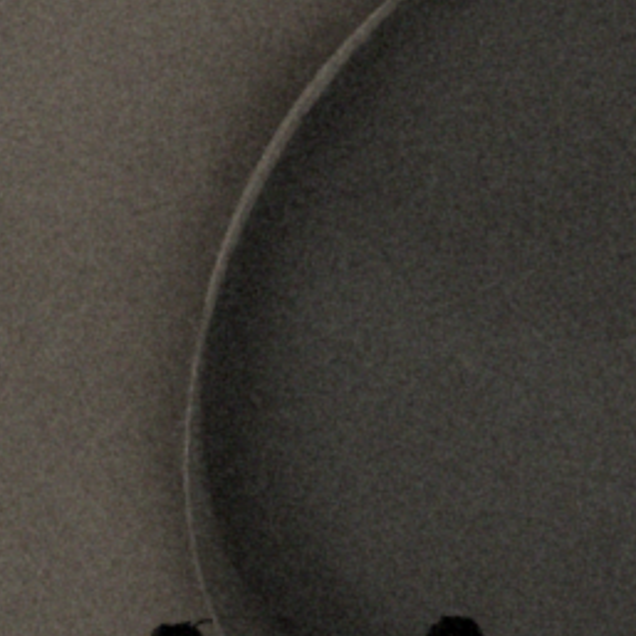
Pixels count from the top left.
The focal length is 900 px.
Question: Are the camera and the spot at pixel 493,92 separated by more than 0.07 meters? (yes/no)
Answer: Yes

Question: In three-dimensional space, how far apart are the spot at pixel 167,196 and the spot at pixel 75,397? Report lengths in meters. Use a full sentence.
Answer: Measured point to point, the spot at pixel 167,196 and the spot at pixel 75,397 are 0.037 meters apart.

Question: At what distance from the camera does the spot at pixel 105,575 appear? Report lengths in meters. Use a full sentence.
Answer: The spot at pixel 105,575 has a depth from the camera of 0.164 meters.

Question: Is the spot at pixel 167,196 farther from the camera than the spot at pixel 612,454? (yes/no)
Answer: No

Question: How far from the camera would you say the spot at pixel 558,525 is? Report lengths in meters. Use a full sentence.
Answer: From the lens, the spot at pixel 558,525 is about 0.196 meters away.

